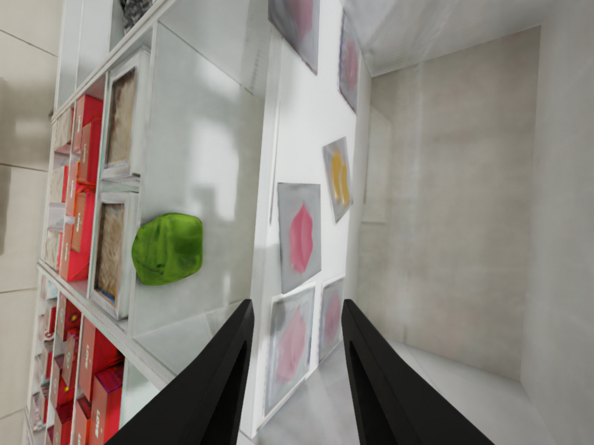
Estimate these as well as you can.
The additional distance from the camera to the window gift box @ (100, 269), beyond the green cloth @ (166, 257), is 5 inches.
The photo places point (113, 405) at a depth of 15 inches.
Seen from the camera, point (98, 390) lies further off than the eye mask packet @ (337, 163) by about 4 inches.
